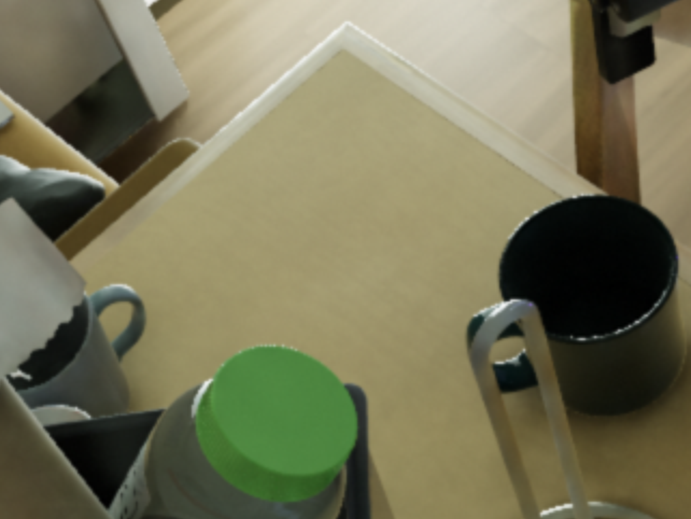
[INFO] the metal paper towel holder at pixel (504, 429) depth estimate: 90 cm
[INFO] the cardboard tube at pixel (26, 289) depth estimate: 77 cm
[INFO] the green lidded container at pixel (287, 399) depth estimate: 74 cm
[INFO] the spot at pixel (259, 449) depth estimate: 72 cm
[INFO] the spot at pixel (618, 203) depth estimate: 114 cm
